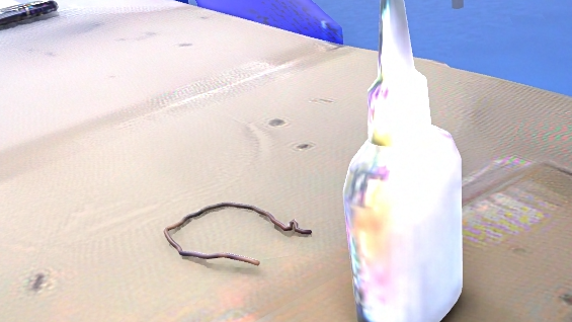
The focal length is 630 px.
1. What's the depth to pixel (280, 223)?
10.6 inches
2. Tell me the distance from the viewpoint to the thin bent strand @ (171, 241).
10.7 inches
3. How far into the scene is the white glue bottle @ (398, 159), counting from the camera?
6.9 inches
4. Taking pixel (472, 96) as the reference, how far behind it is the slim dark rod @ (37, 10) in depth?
13.9 inches
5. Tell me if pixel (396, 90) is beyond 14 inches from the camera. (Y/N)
N
